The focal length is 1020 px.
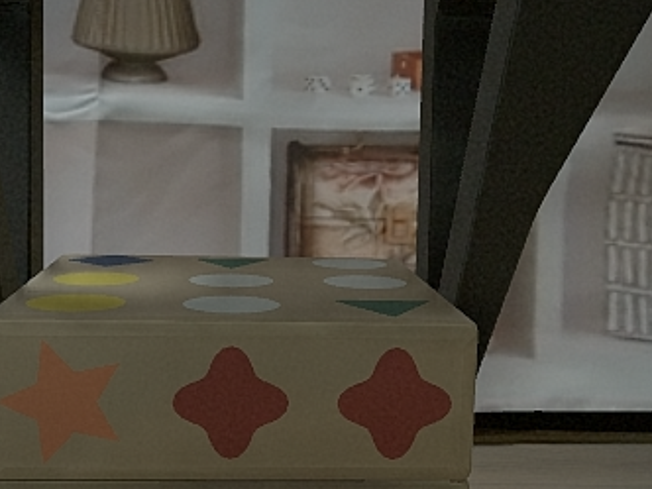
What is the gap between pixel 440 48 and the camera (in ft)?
0.506

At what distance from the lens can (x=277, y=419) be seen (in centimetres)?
11.5

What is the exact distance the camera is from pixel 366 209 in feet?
2.163

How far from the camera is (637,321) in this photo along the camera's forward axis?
67.3cm

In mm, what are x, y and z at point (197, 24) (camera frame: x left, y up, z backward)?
(81, 139, -642)

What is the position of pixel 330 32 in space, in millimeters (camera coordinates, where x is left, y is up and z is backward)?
(-3, 135, -651)

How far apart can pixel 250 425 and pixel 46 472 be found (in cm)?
2.4

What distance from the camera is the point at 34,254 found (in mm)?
143

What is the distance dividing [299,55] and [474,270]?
54.2cm

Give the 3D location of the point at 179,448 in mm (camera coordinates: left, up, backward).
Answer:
(17, -23, -114)

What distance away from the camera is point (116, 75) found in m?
0.632

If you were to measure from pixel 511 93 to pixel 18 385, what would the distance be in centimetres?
6.4

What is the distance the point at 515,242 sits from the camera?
0.124 meters

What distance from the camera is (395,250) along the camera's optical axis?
659 millimetres

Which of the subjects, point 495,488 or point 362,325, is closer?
point 362,325

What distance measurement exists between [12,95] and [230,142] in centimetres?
50.4

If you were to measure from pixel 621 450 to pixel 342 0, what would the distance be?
34.4 cm

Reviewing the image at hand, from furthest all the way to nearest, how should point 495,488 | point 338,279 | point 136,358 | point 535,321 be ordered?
point 535,321
point 495,488
point 338,279
point 136,358

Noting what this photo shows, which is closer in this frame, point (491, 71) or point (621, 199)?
point (491, 71)

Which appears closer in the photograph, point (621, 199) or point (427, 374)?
point (427, 374)

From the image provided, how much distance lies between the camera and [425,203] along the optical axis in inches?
5.97

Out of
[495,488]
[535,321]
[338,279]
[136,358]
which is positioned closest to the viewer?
[136,358]

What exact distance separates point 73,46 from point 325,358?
1.821 feet
